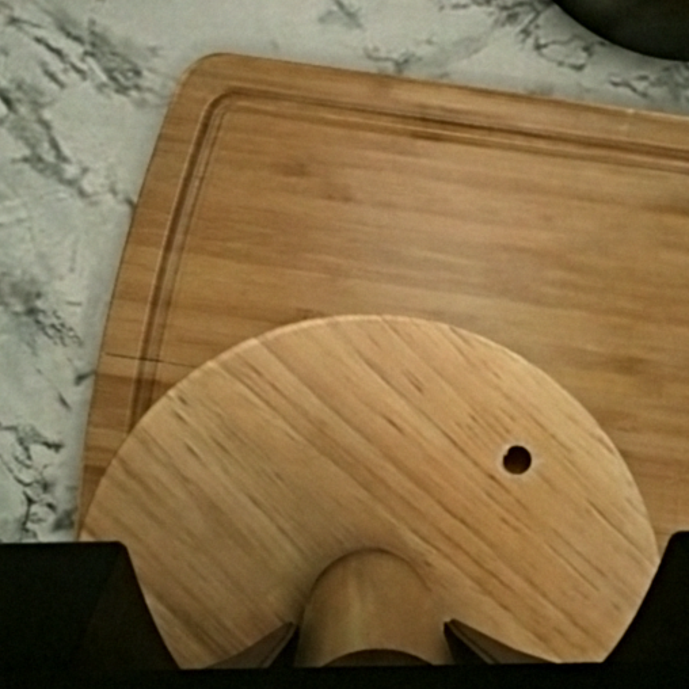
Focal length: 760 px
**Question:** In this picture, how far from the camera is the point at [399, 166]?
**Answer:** I'd estimate 30.6 cm.

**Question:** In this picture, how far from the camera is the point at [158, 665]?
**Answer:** I'd estimate 6.1 cm.

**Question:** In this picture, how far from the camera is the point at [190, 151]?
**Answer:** I'd estimate 30.7 cm.

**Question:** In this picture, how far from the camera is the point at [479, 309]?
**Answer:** I'd estimate 30.3 cm.

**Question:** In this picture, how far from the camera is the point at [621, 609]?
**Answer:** I'd estimate 18.3 cm.

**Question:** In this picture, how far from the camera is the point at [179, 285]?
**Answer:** I'd estimate 30.5 cm.

